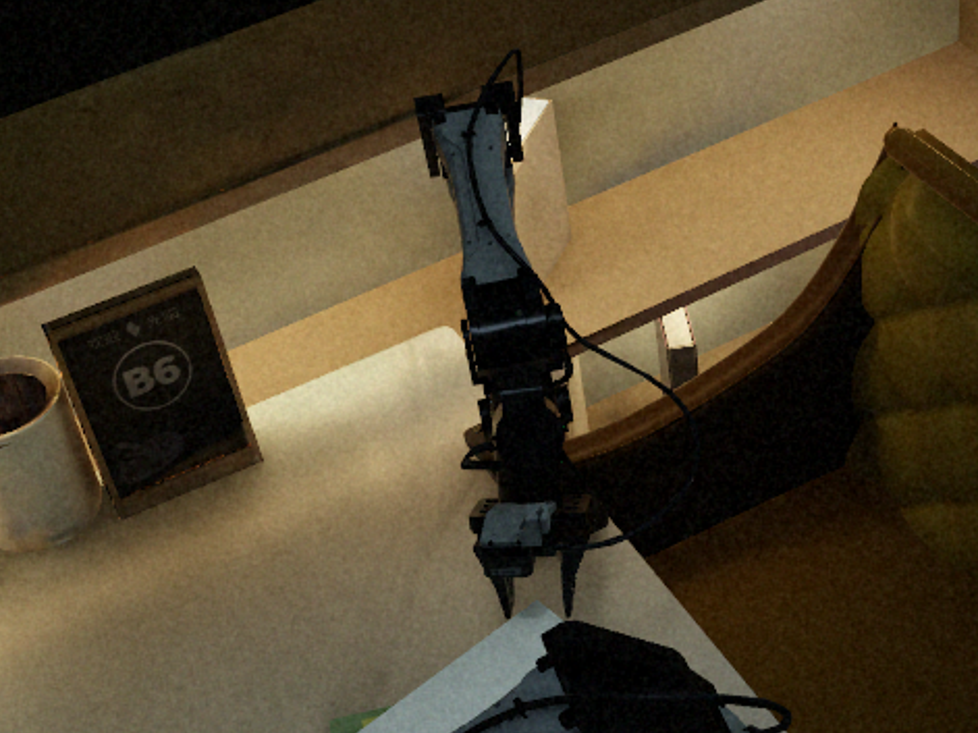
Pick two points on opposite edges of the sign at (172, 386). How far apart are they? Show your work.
True size ≈ 16.1 cm
Opposite edges: (79, 423), (230, 364)
Apparent size = sqrt((230 - 79)^2 + (423 - 364)^2) = 162 px
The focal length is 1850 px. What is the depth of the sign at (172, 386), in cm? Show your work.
Depth = focal length * true size / apparent size = 1850 * 16.1 / 162 = 183.9 cm
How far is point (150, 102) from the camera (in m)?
1.786
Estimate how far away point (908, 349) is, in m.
2.097
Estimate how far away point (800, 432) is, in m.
2.231
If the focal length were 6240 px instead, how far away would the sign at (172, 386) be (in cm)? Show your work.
Depth = focal length * true size / apparent size = 6240 * 16.1 / 162 = 620.1 cm
